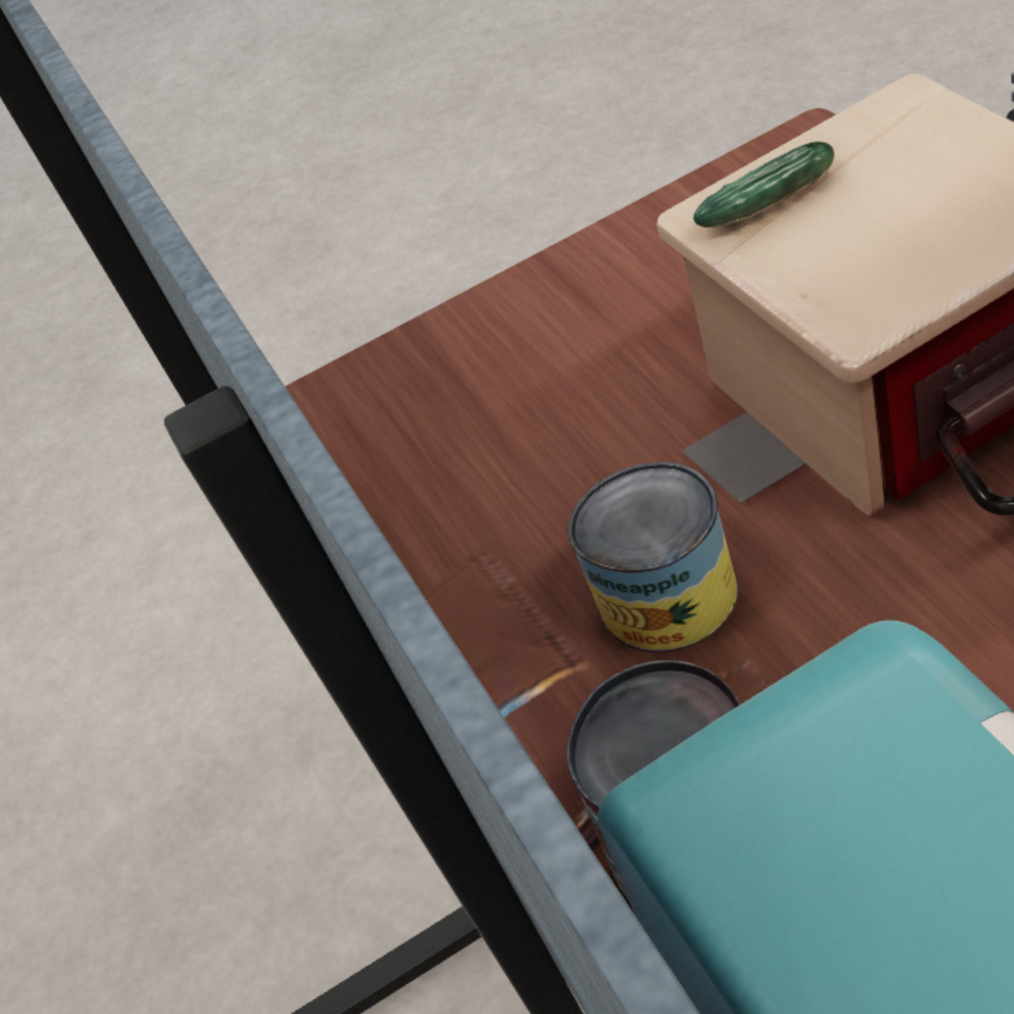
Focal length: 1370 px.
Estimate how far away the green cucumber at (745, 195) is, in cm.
64.6
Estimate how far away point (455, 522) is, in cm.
69.1
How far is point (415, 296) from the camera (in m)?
2.013
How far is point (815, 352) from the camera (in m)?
0.566
